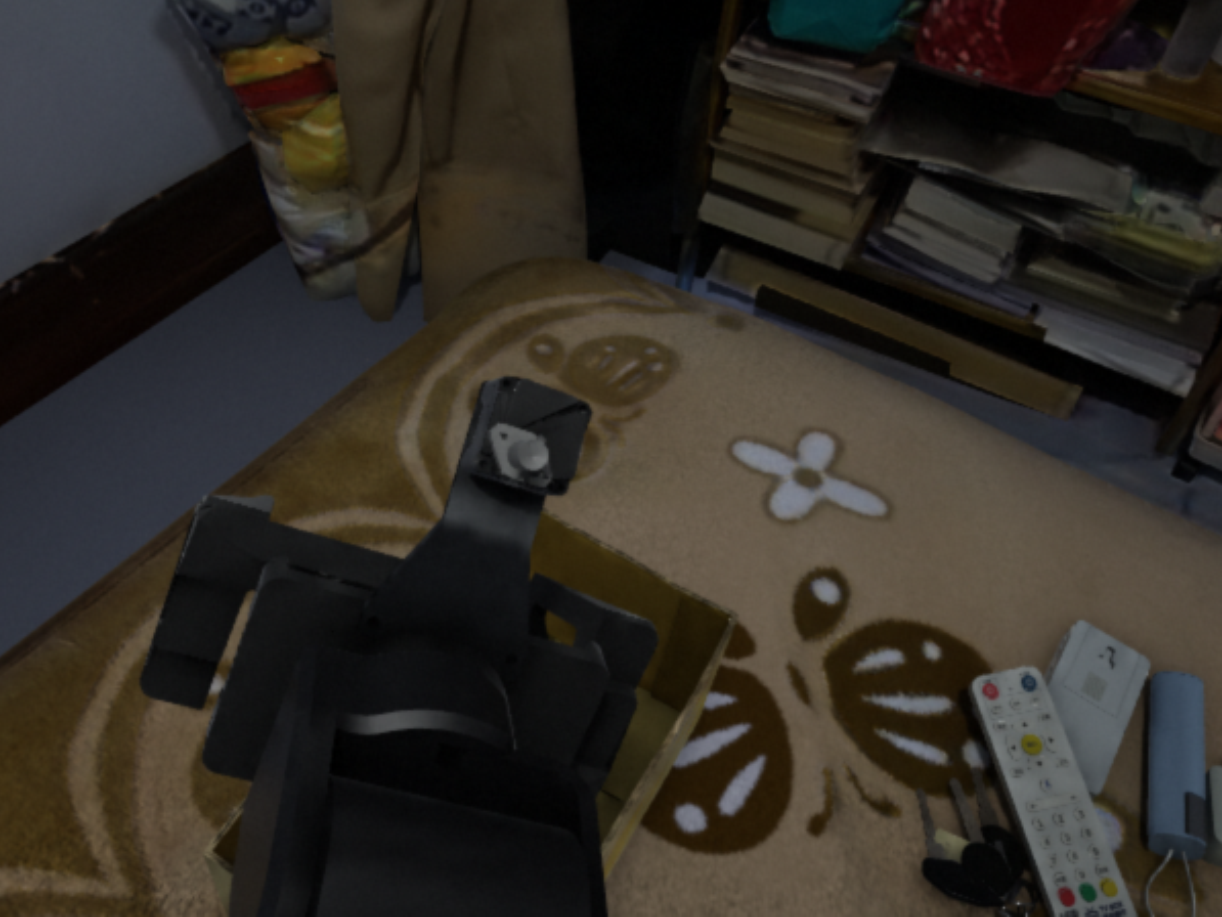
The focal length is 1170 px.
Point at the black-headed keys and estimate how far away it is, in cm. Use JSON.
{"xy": [979, 864], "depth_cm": 63.7}
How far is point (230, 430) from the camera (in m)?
1.574
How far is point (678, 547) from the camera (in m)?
0.778
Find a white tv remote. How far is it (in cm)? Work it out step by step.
Position in the image: (1036, 741)
Edge pixels: (1013, 813), (1084, 786)
Span in pixels = sqrt((1084 - 1013)**2 + (813 - 786)**2) = 76 px
True span ~ 4.4 cm
Depth = focal length * true span / span in pixels = 1170 * 4.4 / 76 = 67.7 cm
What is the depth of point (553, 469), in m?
0.294
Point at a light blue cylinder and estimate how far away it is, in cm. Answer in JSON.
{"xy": [1165, 746], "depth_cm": 68.5}
